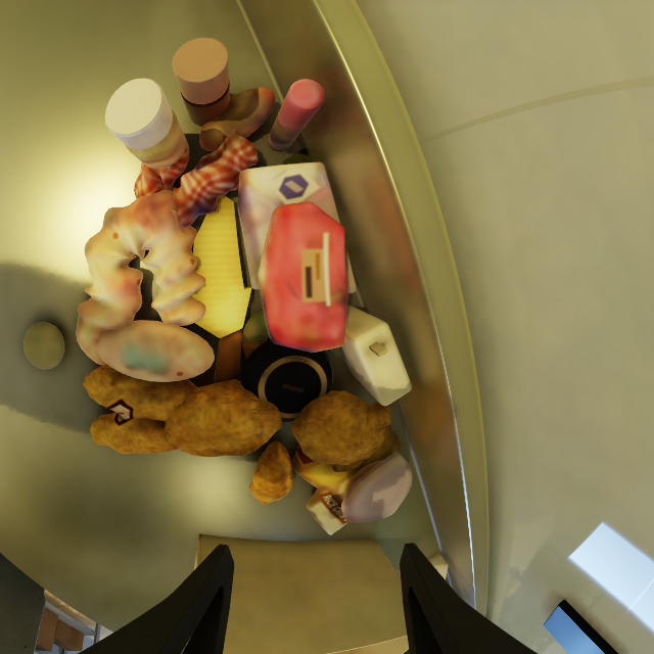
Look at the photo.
d(the pink box seen at (320,300), the pink rounded wedge seen at (376,480)) (cm)	16.5
camera range to pixel (323,1) (cm)	9.7
the black round disc seen at (275,368) / the pink tube seen at (301,111) distance (cm)	15.8
